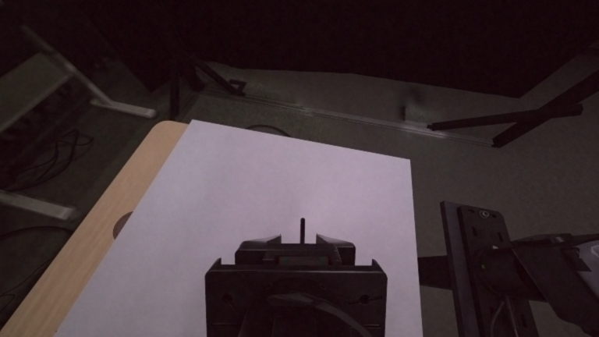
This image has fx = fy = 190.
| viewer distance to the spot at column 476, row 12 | 116.4 cm |
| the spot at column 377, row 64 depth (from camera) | 155.3 cm |
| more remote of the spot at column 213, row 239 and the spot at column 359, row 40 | The spot at column 359, row 40 |
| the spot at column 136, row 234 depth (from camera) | 31.8 cm |
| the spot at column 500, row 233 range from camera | 30.5 cm |
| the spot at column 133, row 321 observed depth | 26.4 cm |
